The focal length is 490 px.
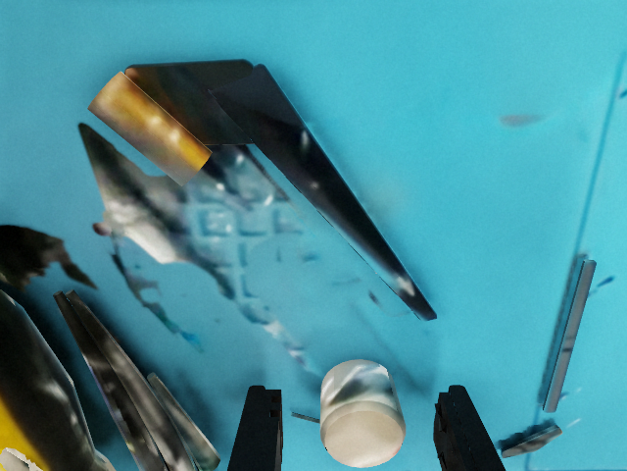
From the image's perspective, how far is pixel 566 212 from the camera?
0.101 m

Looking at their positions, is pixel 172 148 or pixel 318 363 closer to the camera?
pixel 172 148

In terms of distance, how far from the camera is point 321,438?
10.7 cm

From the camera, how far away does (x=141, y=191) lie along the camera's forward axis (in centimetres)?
9.9

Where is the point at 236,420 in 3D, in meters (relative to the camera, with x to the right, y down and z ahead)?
(-0.020, 0.048, 0.126)

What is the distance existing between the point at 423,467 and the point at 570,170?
8.7cm

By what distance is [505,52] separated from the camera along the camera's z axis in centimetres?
8.8

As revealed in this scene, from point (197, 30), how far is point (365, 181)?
42mm

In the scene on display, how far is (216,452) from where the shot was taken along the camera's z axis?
0.123m

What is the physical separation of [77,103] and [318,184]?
1.88 inches

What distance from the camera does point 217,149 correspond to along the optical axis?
3.75 inches

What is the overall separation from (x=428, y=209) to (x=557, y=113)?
3.0cm

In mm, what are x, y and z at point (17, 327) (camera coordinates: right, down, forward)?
(-59, 18, 97)

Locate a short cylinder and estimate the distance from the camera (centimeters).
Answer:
[374, 435], 10.5 centimeters

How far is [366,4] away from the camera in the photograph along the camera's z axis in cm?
8.4

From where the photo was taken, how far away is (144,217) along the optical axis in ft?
0.333
